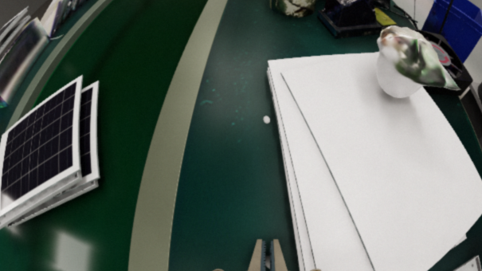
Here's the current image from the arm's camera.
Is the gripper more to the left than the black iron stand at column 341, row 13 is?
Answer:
yes
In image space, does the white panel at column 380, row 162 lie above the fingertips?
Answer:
Yes.
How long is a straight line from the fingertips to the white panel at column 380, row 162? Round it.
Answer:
roughly 0.13 m
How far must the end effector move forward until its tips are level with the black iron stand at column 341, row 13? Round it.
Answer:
0.12 m ahead.
